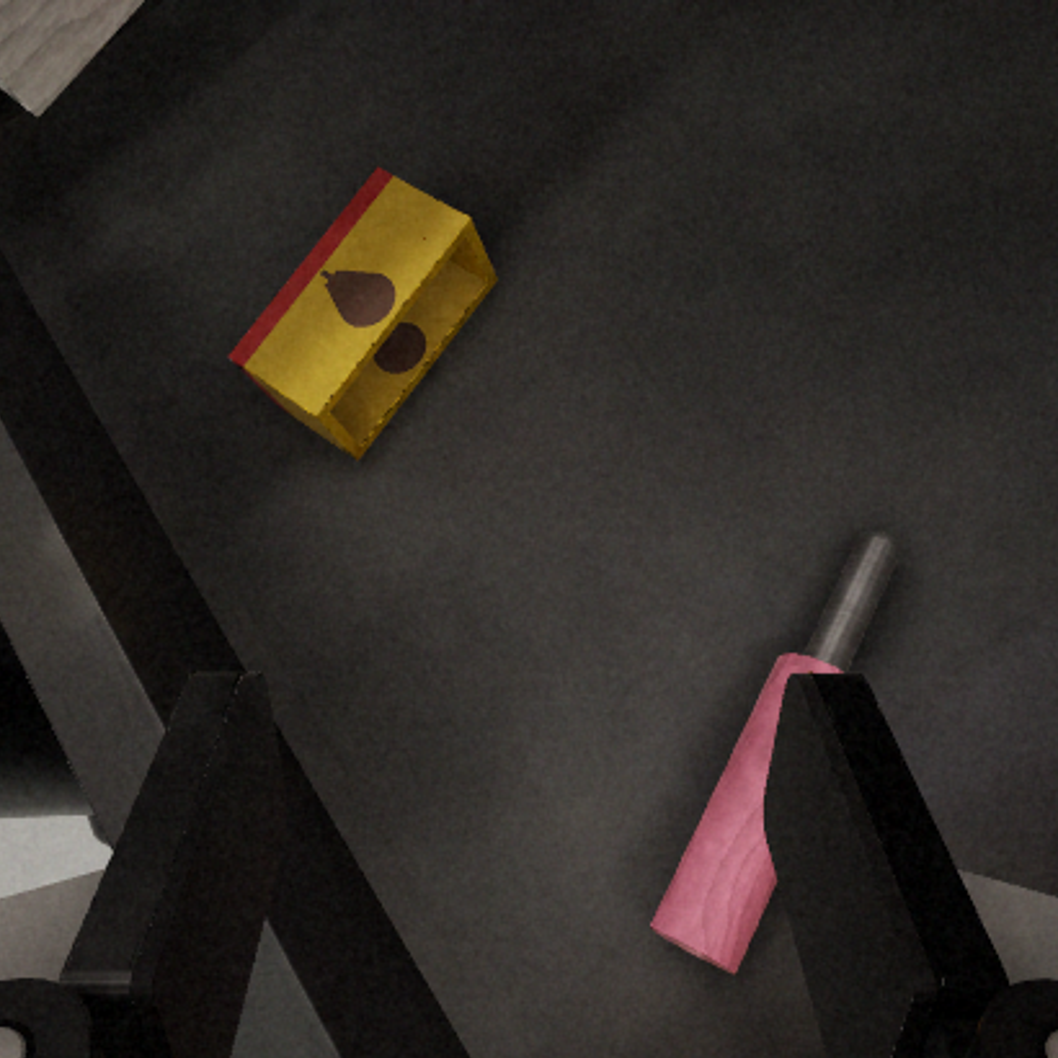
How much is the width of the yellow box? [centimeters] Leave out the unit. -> 4.9
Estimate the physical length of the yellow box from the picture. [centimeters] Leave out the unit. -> 7.7
